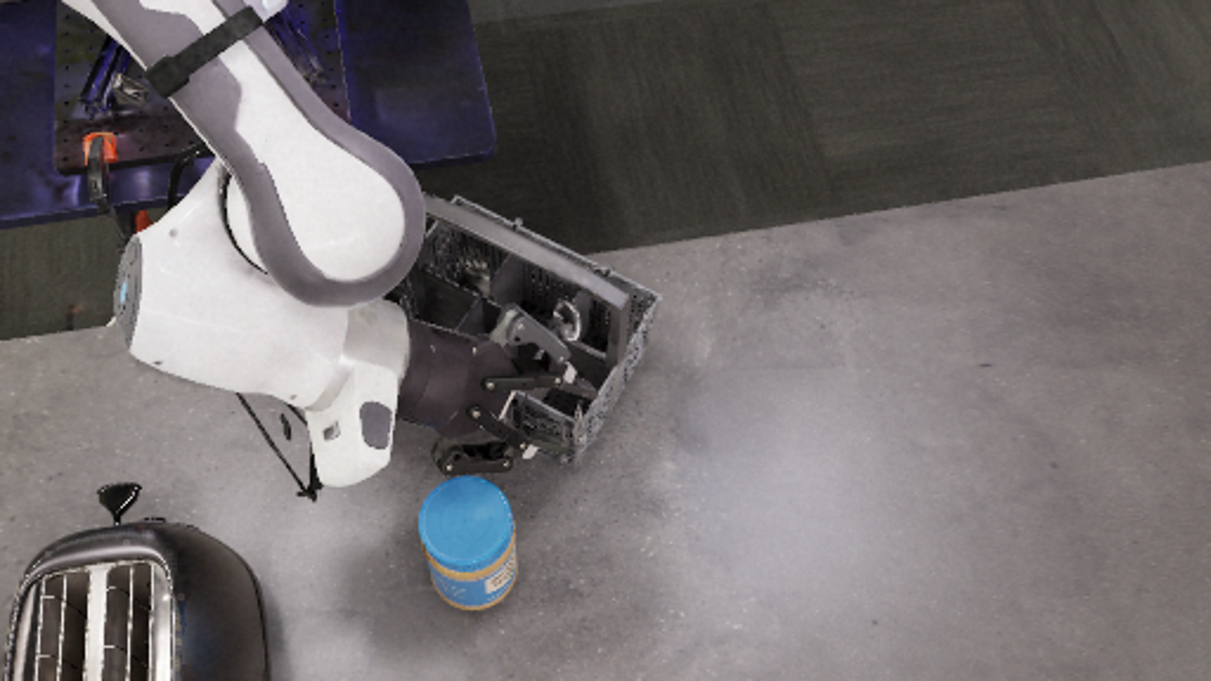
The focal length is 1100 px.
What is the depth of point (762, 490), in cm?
101.2
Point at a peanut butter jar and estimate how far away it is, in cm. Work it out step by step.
Pixel: (493, 582)
Edge pixels: (433, 579), (517, 562)
Span in the image = sqrt((517 - 433)**2 + (579 - 562)**2) = 86 px
Physical span ~ 7.0 cm
Distance from the camera = focal length * physical span / span in the image = 1100 * 7.0 / 86 = 89.5 cm
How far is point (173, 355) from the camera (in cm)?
66.4
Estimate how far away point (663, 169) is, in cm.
239.7
